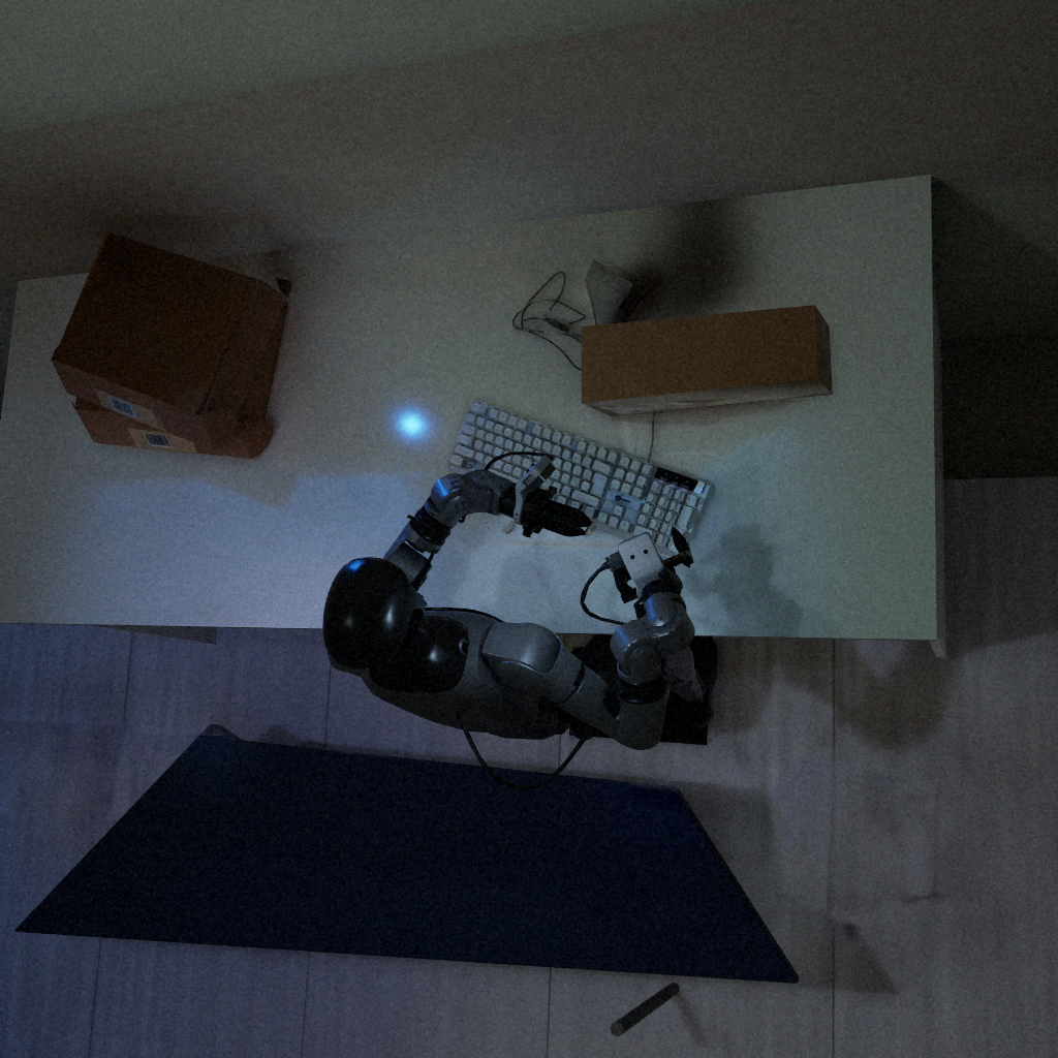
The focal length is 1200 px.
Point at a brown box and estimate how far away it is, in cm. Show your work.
Position in the image: (701, 370)
Opposite edges: (581, 372), (830, 349)
Apparent size = √((830 - 581)² + (372 - 349)²) = 250 px
Real size ≈ 37.2 cm
Distance = focal length × real size / apparent size = 1200 × 37.2 / 250 = 178.6 cm
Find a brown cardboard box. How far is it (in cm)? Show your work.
Position in the image: (180, 330)
Opposite edges: (133, 418), (195, 259)
Apparent size = √((195 - 133)² + (418 - 259)²) = 171 px
Real size ≈ 30.8 cm
Distance = focal length × real size / apparent size = 1200 × 30.8 / 171 = 216.1 cm
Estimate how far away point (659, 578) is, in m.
1.621
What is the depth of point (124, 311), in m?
2.160
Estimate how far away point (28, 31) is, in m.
1.593
